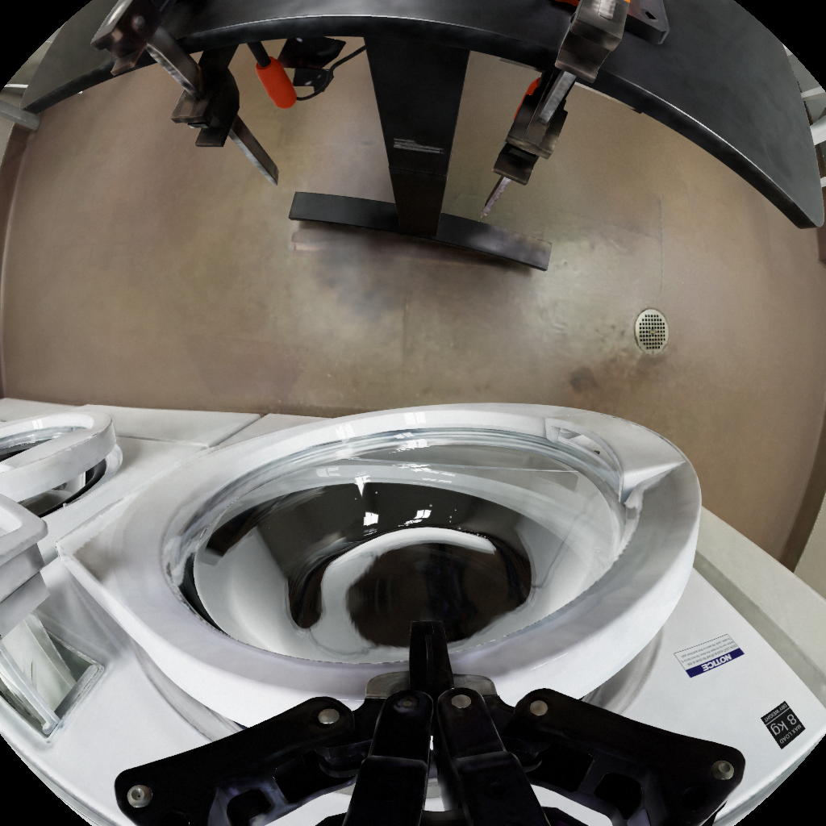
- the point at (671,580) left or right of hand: Right
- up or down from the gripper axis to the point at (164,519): Down
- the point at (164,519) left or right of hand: Left
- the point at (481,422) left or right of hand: Right
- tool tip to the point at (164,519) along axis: 0.138 metres
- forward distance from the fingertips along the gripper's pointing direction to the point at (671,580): 0.018 metres
